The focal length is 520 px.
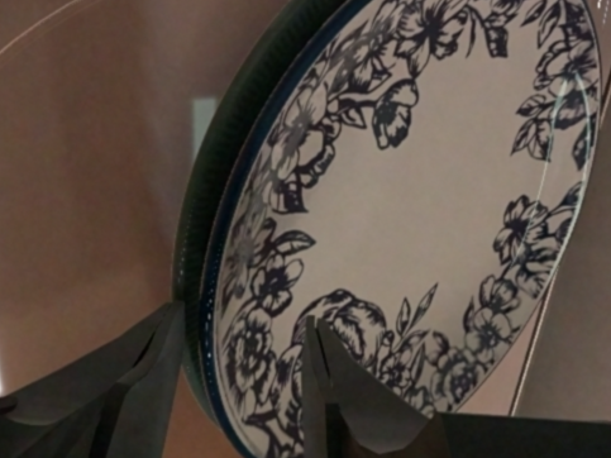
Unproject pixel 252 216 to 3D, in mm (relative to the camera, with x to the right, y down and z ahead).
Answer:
(-15, -4, 144)

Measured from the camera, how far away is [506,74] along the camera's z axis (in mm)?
210

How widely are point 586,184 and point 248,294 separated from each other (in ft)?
0.633

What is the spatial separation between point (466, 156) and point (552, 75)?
54mm

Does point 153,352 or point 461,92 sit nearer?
point 153,352

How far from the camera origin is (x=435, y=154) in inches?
7.97

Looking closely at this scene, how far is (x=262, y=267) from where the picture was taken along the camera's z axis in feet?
0.539

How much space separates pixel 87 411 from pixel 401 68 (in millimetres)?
139

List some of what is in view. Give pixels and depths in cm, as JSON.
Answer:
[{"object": "white plate", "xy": [467, 153], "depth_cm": 21.5}]

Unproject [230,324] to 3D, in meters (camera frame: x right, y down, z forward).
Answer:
(-0.022, 0.027, 0.152)

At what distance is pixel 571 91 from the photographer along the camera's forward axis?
0.757 feet

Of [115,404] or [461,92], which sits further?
[461,92]

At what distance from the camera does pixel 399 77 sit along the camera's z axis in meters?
0.173

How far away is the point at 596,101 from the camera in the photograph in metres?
0.237

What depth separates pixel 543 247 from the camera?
0.898 feet

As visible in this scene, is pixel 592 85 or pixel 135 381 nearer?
pixel 135 381

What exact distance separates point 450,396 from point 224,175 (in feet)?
0.597

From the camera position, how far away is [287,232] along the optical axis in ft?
0.551
